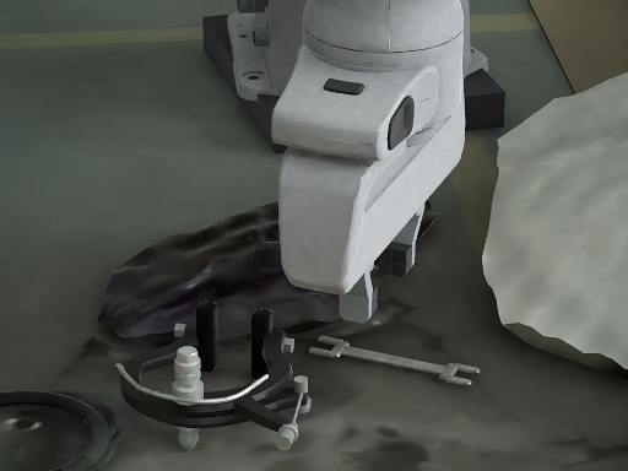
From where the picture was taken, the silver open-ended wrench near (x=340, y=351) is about one hundred thirty-seven centimetres away.
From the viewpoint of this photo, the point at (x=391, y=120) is one hundred twenty-two centimetres away.
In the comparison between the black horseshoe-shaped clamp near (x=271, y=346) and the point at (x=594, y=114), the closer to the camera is the black horseshoe-shaped clamp near (x=271, y=346).
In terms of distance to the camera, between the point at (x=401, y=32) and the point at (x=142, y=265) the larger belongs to the point at (x=142, y=265).
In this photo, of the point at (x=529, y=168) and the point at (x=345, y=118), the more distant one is the point at (x=529, y=168).
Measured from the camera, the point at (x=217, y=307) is one hundred thirty-eight centimetres away.
